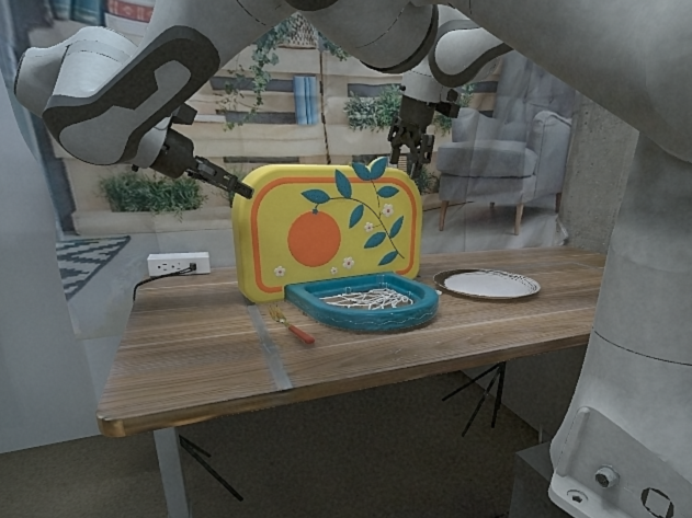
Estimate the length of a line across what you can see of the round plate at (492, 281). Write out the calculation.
Actual span ~ 26.0 cm
Edges: (433, 278), (540, 288)
Span in the image = sqrt((540 - 433)**2 + (288 - 278)**2) = 107 px
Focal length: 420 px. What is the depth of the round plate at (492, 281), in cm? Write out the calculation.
Distance = focal length * actual span / span in the image = 420 * 26.0 / 107 = 102.1 cm
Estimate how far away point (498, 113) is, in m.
1.381
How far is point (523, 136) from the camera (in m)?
1.481
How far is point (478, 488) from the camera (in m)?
1.619
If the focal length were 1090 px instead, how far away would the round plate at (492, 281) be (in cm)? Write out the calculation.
Distance = focal length * actual span / span in the image = 1090 * 26.0 / 107 = 264.9 cm
